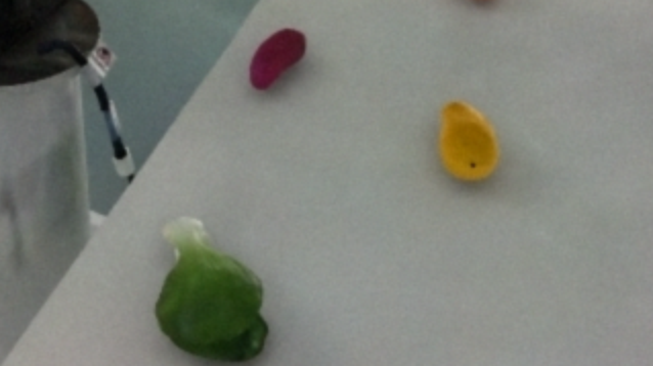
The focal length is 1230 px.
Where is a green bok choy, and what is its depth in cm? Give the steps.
Pixel: (199, 319)
Opposite edges: (164, 286), (261, 294)
Apparent size = √((261 - 164)² + (294 - 286)²) = 97 px
Real size ≈ 9.2 cm
Distance from the camera = focal length × real size / apparent size = 1230 × 9.2 / 97 = 116.7 cm
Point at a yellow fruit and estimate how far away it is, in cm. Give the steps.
Pixel: (471, 154)
Opposite edges: (440, 141), (497, 141)
Apparent size = 497 - 440 = 57 px
Real size ≈ 6.3 cm
Distance from the camera = focal length × real size / apparent size = 1230 × 6.3 / 57 = 135.9 cm
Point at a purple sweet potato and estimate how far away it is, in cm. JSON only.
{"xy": [287, 46], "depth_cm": 150.9}
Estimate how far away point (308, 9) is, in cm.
164.0
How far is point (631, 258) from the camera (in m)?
1.31
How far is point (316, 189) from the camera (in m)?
1.36
